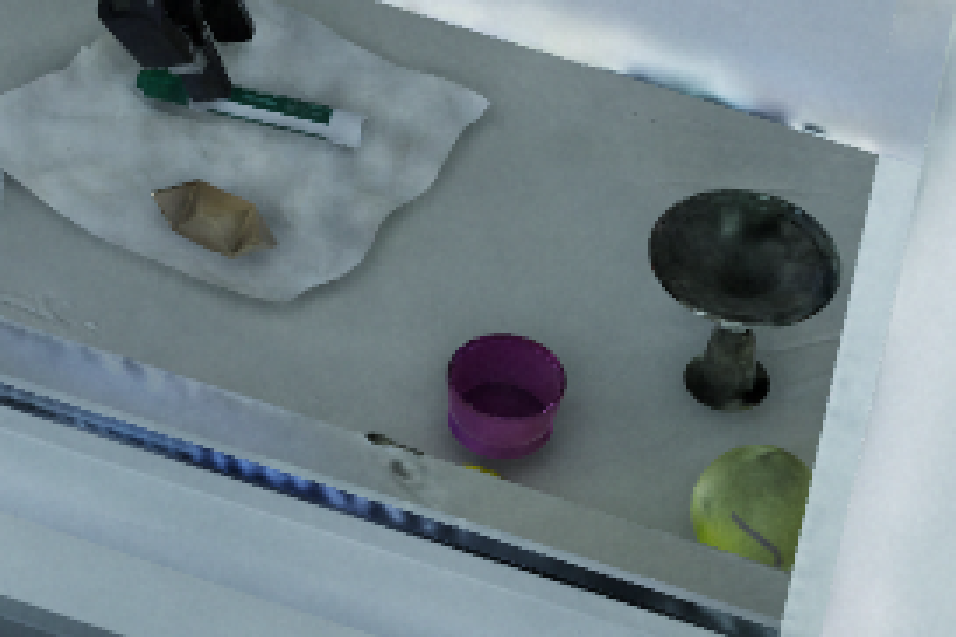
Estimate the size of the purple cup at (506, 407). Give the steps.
Actual size ≈ 6.4 cm
Opposite edges: (506, 333), (506, 458)
Apparent size = 458 - 333 = 125 px
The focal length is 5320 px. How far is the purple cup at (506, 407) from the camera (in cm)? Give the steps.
Distance from the camera = focal length × actual size / apparent size = 5320 × 6.4 / 125 = 272.4 cm
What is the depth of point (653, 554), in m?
2.47
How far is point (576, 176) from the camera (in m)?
2.76
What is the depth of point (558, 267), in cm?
270.7
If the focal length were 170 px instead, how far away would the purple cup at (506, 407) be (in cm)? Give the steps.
Distance from the camera = focal length × actual size / apparent size = 170 × 6.4 / 125 = 8.7 cm
